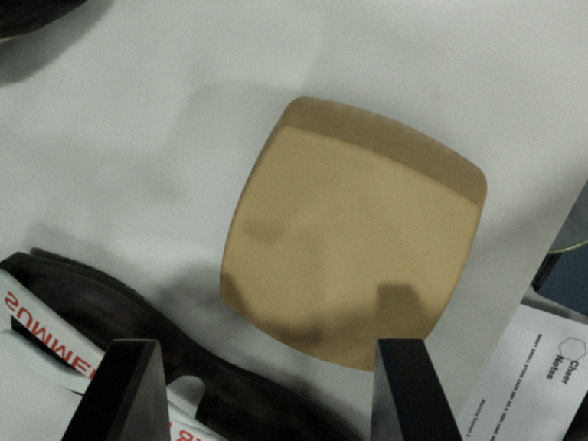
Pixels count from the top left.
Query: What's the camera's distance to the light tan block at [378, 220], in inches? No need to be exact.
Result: The range from the camera to the light tan block at [378, 220] is 5 inches.
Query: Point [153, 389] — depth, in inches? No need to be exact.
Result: The distance between the lens and point [153, 389] is 3 inches.
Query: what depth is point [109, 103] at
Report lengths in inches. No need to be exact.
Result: Point [109, 103] is at a depth of 7 inches.
